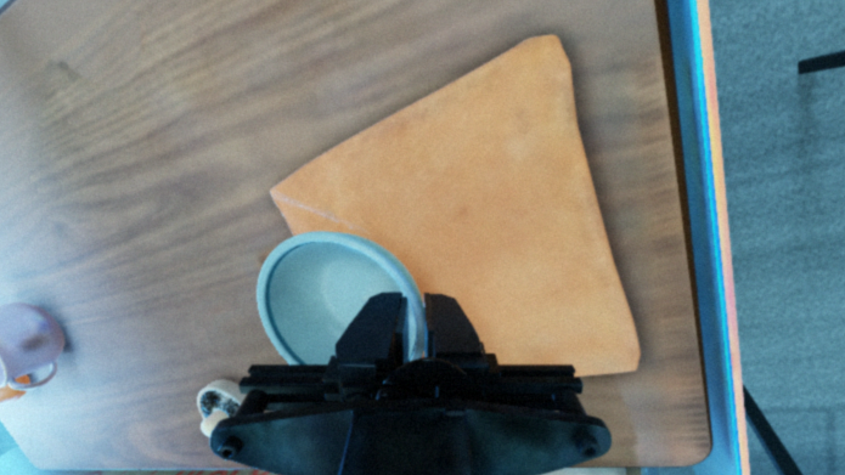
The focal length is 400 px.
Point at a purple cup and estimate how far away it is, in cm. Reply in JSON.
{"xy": [1, 344], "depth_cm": 28.9}
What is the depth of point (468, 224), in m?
0.18
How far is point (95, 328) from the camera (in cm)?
31.3
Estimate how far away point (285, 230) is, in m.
0.22
